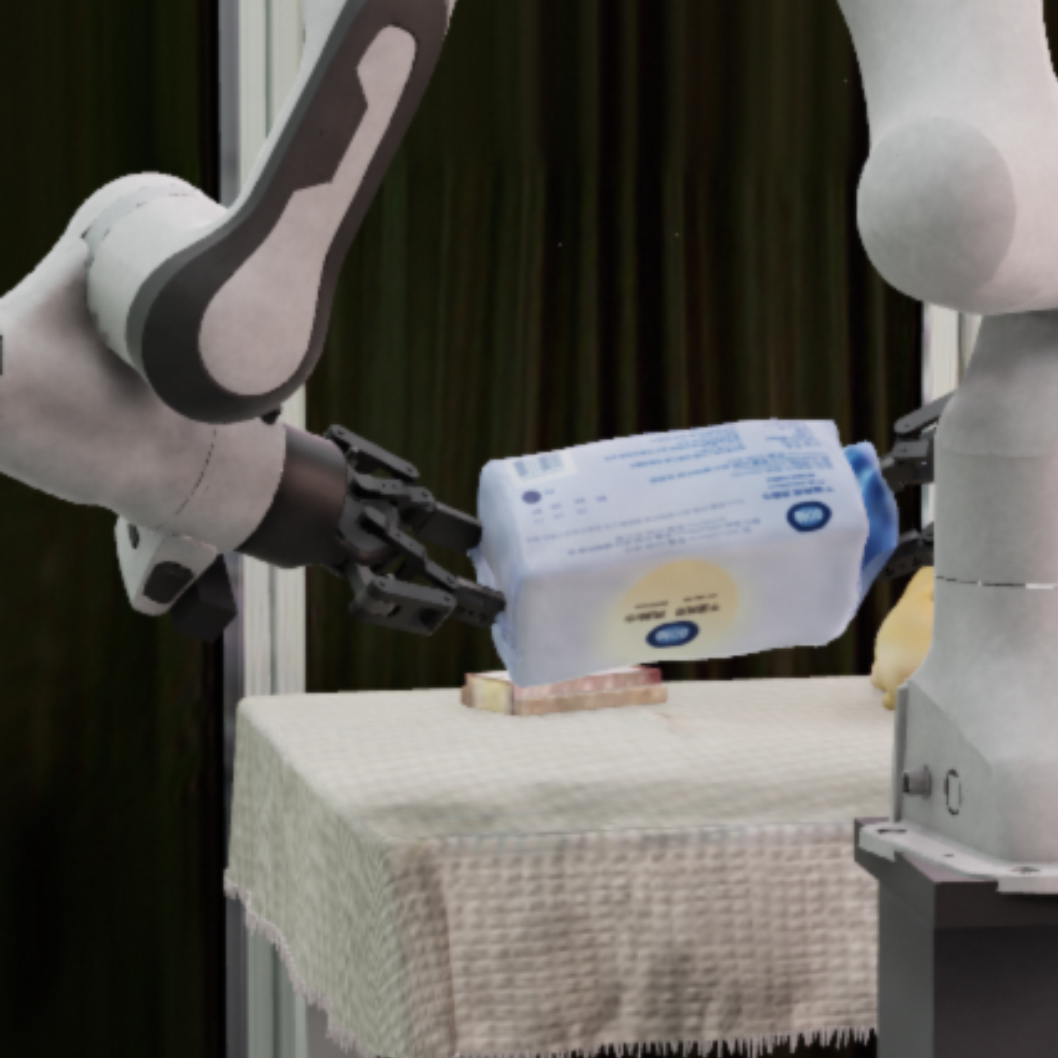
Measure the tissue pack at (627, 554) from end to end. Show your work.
True size: about 23.8 cm
Endpoints: (477, 576), (896, 515)
Size in pixels = sqrt((896 - 477)^2 + (576 - 515)^2) = 423 px
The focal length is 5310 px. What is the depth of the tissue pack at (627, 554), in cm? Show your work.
Distance = focal length * true size / size in pixels = 5310 * 23.8 / 423 = 298.8 cm
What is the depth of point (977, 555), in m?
2.705
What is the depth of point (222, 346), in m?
2.713
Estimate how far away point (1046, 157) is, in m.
2.637
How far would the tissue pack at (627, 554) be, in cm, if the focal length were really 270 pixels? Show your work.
Distance = focal length * true size / size in pixels = 270 * 23.8 / 423 = 15.2 cm
